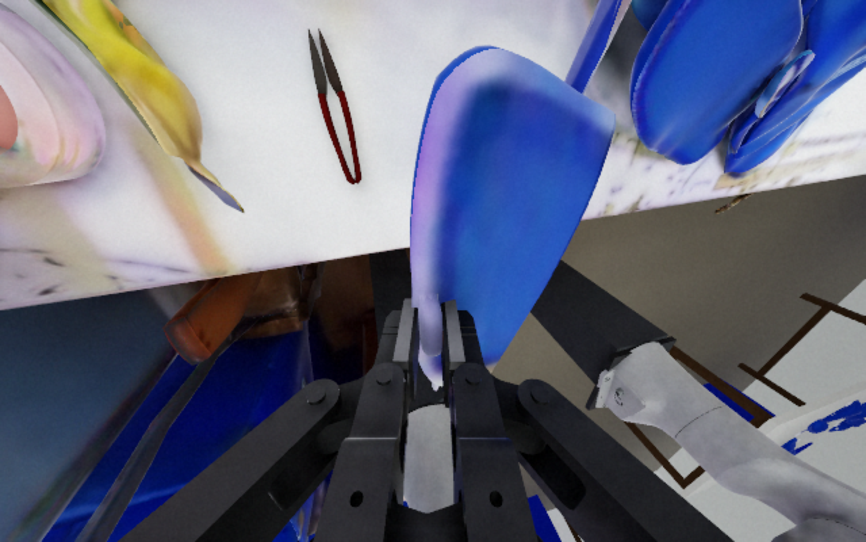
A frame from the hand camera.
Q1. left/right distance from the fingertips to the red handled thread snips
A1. Left: 7.9 centimetres

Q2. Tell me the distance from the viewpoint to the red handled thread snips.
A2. Approximately 19.2 centimetres

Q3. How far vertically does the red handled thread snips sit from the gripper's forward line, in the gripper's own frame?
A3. Up: 12.0 centimetres

